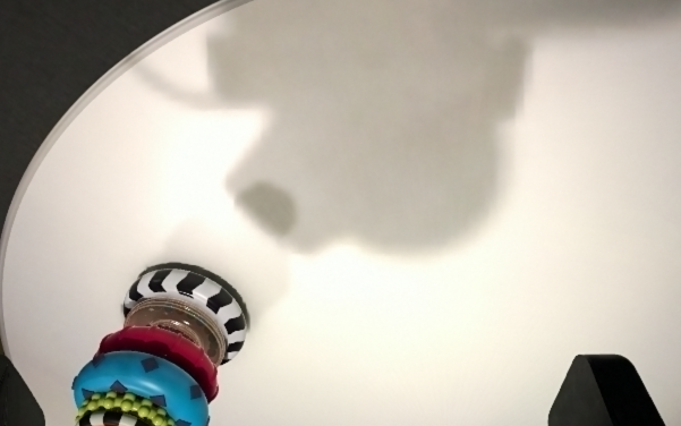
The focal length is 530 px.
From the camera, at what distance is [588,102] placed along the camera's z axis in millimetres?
318

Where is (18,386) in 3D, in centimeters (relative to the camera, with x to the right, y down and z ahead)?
(-5.0, 2.7, 8.2)

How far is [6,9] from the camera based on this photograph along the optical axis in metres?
1.455

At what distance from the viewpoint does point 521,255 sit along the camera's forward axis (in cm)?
38.3

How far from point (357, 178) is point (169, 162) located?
0.451 feet

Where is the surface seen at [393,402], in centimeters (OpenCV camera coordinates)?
(4.9, 17.6, 49.0)

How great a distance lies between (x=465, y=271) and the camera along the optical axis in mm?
398

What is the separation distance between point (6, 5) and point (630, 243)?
1.670 m

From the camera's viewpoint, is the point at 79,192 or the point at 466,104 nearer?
the point at 466,104

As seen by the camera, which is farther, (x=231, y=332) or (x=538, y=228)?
(x=231, y=332)

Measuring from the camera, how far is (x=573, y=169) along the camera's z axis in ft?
1.123

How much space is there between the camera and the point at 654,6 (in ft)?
0.938

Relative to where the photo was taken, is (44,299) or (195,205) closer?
(195,205)

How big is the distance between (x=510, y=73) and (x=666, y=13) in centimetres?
8.4

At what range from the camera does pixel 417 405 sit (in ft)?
1.599

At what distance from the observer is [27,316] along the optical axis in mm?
497

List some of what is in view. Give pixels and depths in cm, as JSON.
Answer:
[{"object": "blue ring", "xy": [145, 375], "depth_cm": 34.6}]
